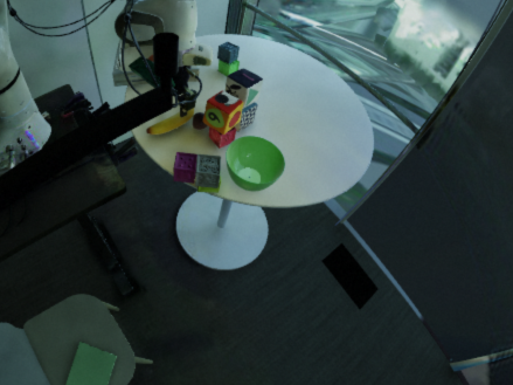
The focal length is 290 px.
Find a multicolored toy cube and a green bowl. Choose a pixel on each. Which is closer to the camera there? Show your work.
Multicolored toy cube: at (222, 108), depth ≈ 71.7 cm
Green bowl: at (262, 169), depth ≈ 79.1 cm
Comparison: 71.7 < 79.1
Closer: multicolored toy cube
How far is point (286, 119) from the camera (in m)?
0.922
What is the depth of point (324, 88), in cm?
105.2
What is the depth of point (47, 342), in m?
1.034
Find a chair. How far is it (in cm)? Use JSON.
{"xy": [30, 364], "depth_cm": 91.9}
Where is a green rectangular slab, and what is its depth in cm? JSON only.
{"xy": [84, 371], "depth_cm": 99.0}
